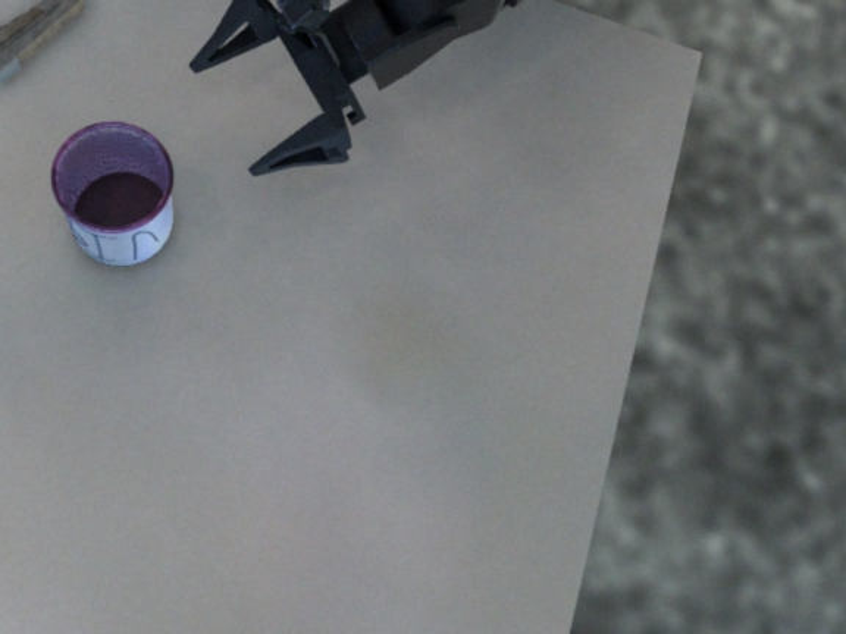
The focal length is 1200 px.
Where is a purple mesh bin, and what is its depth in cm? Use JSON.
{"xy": [115, 213], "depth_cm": 99.7}
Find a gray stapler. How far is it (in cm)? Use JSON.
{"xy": [37, 35], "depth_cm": 102.0}
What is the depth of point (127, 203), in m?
1.002
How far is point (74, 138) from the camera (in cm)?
91.3
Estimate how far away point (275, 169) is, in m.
0.957
